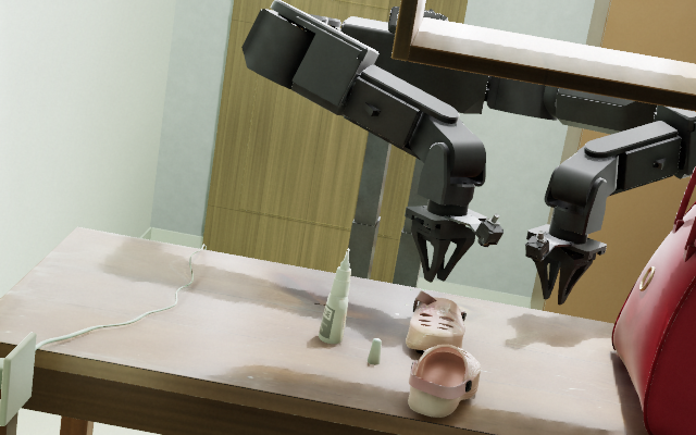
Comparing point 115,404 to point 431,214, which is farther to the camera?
point 431,214

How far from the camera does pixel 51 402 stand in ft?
4.872

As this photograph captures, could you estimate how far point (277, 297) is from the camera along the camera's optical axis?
173.1cm

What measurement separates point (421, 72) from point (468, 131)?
0.383 metres

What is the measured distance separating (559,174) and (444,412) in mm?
463

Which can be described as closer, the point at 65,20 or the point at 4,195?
the point at 4,195

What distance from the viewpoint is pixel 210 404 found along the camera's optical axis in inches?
57.67

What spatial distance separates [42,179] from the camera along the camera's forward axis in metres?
3.218

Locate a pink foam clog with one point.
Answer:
(439, 318)

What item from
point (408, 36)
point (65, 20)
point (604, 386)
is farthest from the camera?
point (65, 20)

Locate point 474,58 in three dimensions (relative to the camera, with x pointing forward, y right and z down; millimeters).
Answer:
(1268, 134, -168)

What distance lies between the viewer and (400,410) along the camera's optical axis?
143.6 centimetres

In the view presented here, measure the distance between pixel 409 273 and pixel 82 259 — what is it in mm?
718

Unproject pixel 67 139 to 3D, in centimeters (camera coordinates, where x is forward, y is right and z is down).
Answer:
(337.2, -78.6, -21.8)

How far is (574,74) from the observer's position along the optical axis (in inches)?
49.68

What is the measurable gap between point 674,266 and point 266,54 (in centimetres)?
63.1

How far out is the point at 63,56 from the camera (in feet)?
10.503

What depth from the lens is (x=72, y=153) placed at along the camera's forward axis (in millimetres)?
3437

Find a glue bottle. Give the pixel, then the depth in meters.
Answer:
(338,289), 1.584 meters
